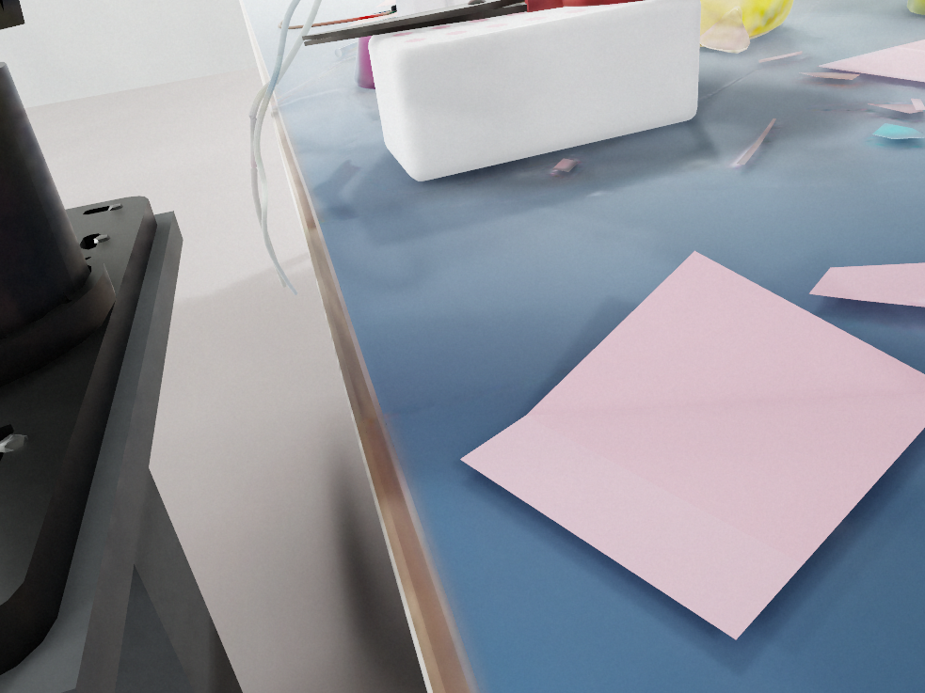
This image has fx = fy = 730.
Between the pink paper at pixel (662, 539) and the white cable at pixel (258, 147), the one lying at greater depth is the white cable.
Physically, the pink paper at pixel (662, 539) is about 0.054 m in length.
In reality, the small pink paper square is 0.055 m wide.
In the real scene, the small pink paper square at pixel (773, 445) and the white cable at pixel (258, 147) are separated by 0.406 m, point to point.
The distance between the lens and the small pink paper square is 0.128 m.
